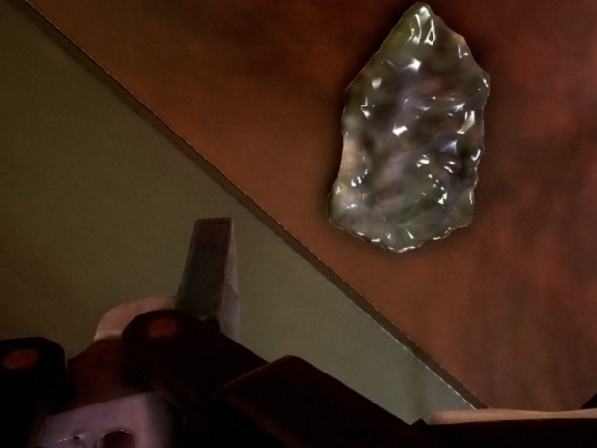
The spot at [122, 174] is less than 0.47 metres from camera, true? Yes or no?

yes

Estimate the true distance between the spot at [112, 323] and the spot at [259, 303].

0.121 metres

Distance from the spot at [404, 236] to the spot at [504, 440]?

0.139 metres

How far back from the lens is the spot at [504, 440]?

0.096 metres

